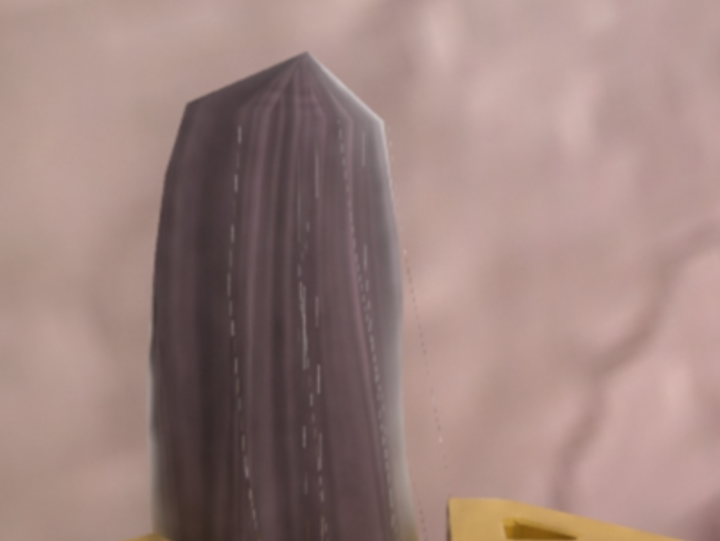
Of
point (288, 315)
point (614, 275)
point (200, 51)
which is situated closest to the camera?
point (288, 315)

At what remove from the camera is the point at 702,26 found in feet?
0.517

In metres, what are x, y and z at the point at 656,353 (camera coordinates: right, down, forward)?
(0.039, 0.011, 0.166)

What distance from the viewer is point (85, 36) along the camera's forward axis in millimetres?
133

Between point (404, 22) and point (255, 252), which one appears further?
point (404, 22)

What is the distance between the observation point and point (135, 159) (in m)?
0.137

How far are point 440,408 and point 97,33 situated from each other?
6.0 cm

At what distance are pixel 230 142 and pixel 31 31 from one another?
62 millimetres

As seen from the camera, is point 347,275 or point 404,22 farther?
point 404,22

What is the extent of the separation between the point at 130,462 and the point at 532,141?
2.37 inches

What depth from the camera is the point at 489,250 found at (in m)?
0.152

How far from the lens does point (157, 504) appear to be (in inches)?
3.32

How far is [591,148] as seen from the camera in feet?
0.508

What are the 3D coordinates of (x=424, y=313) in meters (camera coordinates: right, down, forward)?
(0.008, 0.005, 0.151)

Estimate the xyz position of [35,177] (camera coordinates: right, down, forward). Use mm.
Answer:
(-34, -10, 135)

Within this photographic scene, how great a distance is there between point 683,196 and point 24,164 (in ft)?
0.268

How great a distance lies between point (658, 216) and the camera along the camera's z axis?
0.161m

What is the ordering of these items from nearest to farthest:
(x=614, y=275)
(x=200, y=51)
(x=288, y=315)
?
(x=288, y=315) < (x=200, y=51) < (x=614, y=275)

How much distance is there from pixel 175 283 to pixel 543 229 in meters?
0.084

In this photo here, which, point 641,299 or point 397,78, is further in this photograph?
point 641,299

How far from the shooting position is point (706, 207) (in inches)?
6.46

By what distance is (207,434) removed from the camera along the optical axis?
79 mm
